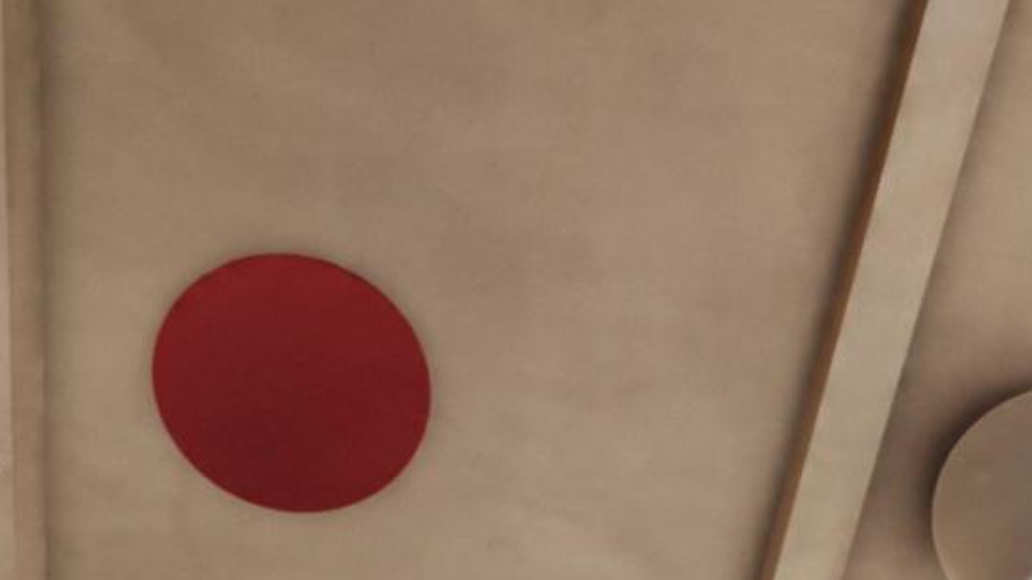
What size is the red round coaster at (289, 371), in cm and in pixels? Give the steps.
Physical span: about 8.8 cm
Opposite edges: (164, 319), (419, 447)
Apparent span = sqrt((419 - 164)^2 + (447 - 319)^2) = 285 px
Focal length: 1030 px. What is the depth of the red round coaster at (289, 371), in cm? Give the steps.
Depth = focal length * physical span / apparent span = 1030 * 8.8 / 285 = 31.8 cm
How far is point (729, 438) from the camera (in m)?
0.336
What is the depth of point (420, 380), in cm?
32.7
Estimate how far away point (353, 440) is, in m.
0.333
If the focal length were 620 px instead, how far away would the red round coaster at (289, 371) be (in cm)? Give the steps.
Depth = focal length * physical span / apparent span = 620 * 8.8 / 285 = 19.1 cm
